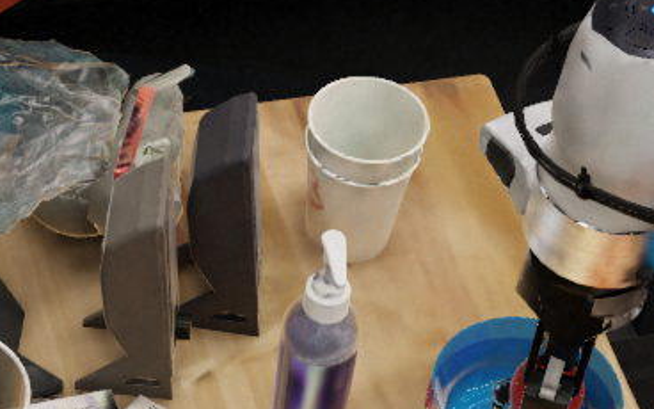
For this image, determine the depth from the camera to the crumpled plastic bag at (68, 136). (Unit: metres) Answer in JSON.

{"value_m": 1.71}

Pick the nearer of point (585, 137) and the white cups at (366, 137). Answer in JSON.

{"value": "point (585, 137)"}

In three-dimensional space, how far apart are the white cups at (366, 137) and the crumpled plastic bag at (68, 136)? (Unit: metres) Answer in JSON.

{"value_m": 0.25}

